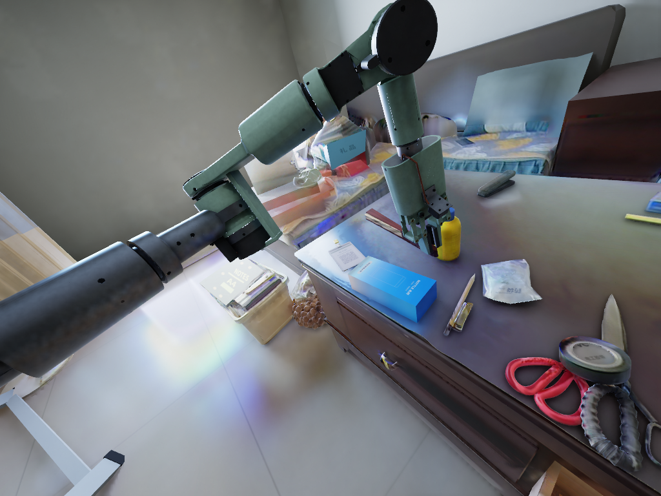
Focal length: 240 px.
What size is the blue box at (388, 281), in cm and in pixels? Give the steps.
Real span ~ 18.2 cm
Opposite edges: (357, 265), (431, 304)
Span in pixels = sqrt((431 - 357)**2 + (304 - 265)**2) = 84 px
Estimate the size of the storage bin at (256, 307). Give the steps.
Real span ~ 48.1 cm
Opposite edges: (227, 262), (285, 325)
Span in pixels = sqrt((285 - 227)**2 + (325 - 262)**2) = 86 px
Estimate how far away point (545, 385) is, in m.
0.325
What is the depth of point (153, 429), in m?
0.967
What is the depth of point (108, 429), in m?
1.017
